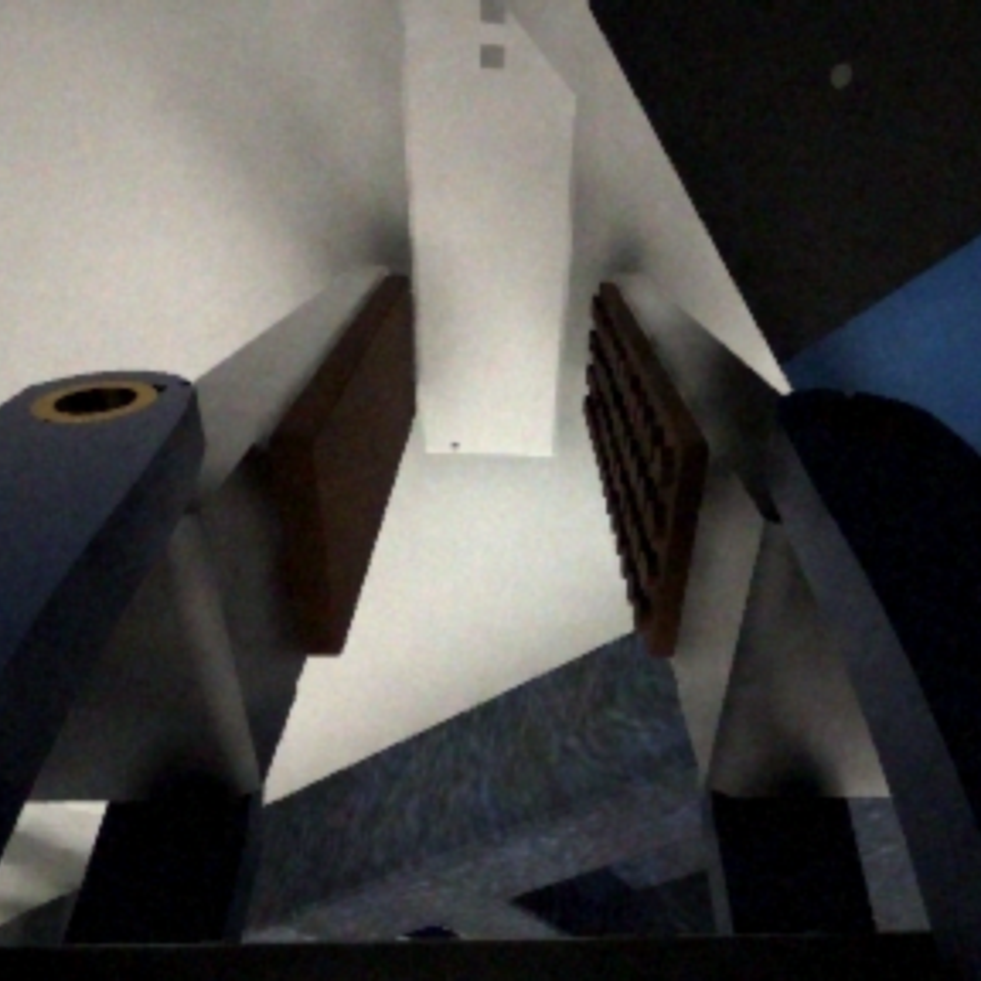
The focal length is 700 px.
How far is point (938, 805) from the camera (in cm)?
1.9
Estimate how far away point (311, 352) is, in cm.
6.1
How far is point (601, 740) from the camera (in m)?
0.131
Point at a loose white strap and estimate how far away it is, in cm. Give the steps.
Location: (522, 127)
Edges: (487, 24), (487, 453)
Apparent size = 453 − 24 = 429 px
Actual size ≈ 5.6 cm
Distance = focal length × actual size ÷ apparent size = 700 × 5.6 ÷ 429 = 9.1 cm
